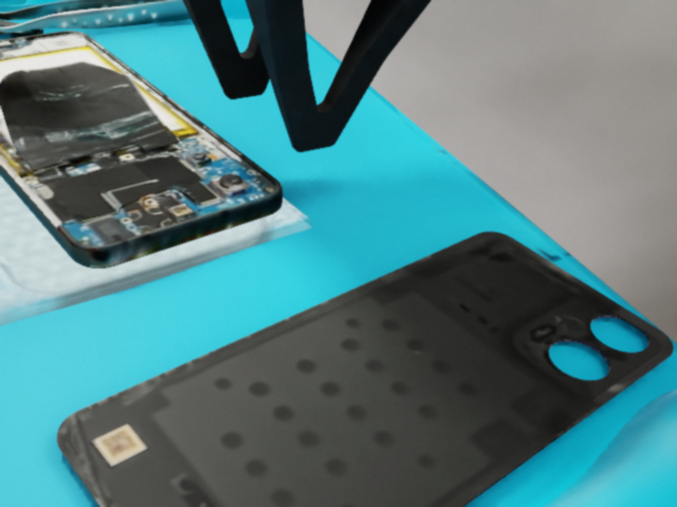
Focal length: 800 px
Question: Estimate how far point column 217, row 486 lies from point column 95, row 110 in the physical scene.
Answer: 169 millimetres

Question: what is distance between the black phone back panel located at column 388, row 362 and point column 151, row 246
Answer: 82 millimetres

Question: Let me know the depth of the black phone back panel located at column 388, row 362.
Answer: 223 millimetres

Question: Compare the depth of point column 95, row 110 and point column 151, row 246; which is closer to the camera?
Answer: point column 151, row 246

